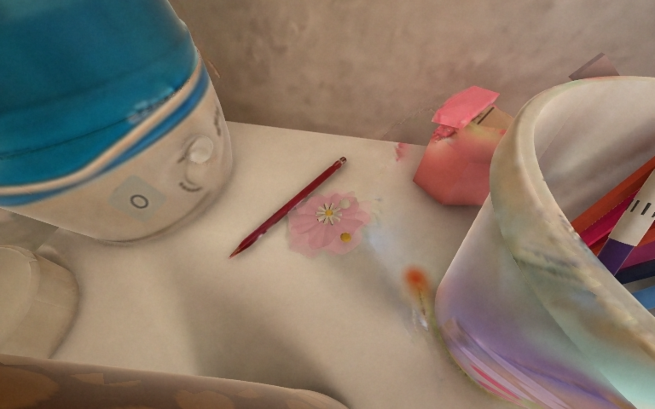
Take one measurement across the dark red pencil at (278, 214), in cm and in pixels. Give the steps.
True size ≈ 15.8 cm
Edge pixels: (228, 258), (344, 157)
Size in pixels = √((344 − 228)² + (258 − 157)²) = 154 px
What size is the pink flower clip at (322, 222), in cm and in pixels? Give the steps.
True size ≈ 7.6 cm
Edge pixels: (288, 225), (370, 220)
Size in pixels = √((370 − 288)² + (225 − 220)²) = 82 px
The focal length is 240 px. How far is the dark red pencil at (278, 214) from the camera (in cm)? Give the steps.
Depth = focal length × true size ÷ size in pixels = 240 × 15.8 ÷ 154 = 24.6 cm
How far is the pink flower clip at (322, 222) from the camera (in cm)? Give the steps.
Depth = focal length × true size ÷ size in pixels = 240 × 7.6 ÷ 82 = 22.2 cm
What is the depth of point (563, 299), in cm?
6.4
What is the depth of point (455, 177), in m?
0.217
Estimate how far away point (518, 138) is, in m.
0.086
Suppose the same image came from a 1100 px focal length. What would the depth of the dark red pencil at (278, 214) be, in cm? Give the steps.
Depth = focal length × true size ÷ size in pixels = 1100 × 15.8 ÷ 154 = 112.9 cm
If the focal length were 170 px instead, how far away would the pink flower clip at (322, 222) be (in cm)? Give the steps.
Depth = focal length × true size ÷ size in pixels = 170 × 7.6 ÷ 82 = 15.8 cm
